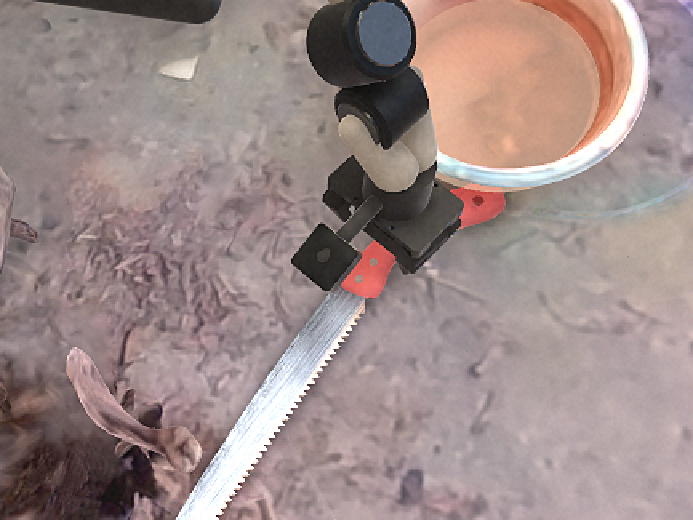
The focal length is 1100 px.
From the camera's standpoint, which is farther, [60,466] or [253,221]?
[253,221]

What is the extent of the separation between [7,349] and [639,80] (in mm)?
612

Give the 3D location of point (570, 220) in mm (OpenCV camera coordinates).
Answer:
(208, -37, 1033)

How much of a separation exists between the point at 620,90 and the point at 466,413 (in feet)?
1.06

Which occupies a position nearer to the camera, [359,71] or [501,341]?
[359,71]

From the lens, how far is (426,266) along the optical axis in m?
1.02

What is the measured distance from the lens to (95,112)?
43.20 inches

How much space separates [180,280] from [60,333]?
120 mm

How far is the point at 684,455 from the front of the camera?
952mm

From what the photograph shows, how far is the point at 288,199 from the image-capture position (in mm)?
1050

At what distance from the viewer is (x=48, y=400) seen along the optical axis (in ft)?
3.21

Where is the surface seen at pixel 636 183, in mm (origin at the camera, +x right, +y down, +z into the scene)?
(271, -72, 1042)

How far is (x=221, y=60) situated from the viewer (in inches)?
43.72

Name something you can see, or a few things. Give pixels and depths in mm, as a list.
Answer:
- hand saw (207, 496): 943 mm

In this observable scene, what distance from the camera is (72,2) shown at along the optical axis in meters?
1.06

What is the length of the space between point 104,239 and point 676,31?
23.40 inches

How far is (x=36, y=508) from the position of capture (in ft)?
3.06

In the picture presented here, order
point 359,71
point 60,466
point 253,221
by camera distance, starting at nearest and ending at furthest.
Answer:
1. point 359,71
2. point 60,466
3. point 253,221
